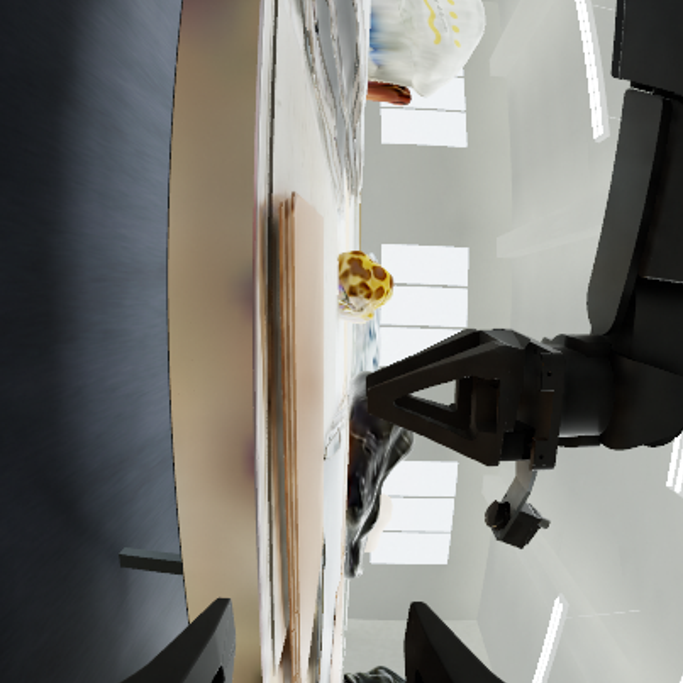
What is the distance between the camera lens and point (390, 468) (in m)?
1.016

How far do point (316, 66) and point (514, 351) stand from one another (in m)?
0.171

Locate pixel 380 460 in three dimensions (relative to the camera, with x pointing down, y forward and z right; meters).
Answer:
(0.230, 0.975, 0.077)

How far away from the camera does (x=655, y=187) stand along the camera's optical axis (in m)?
0.229

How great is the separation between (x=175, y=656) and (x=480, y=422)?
0.752ft

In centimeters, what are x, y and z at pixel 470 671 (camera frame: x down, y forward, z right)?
(5.0, 6.5, 2.1)

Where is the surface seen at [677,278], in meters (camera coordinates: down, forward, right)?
(-0.041, 0.248, 0.191)

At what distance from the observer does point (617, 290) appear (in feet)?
0.880

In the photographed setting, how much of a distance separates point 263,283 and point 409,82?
782 millimetres

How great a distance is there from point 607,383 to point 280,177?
0.731 feet

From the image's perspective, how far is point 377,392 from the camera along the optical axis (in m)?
0.280

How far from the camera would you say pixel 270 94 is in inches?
5.49

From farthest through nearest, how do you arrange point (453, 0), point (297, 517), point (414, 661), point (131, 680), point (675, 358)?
point (453, 0) > point (675, 358) > point (297, 517) > point (414, 661) > point (131, 680)

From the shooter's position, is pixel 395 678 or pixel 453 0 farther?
pixel 395 678

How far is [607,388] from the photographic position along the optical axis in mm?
270

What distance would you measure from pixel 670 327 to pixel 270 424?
0.819 ft

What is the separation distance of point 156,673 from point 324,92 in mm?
268

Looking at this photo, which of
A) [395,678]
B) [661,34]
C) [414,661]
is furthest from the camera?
[395,678]

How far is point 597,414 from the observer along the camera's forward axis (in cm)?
27.2

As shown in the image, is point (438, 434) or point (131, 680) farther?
point (438, 434)

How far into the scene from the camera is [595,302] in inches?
11.70

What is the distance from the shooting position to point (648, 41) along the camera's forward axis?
0.199 m

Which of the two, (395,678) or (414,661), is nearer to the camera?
(414,661)
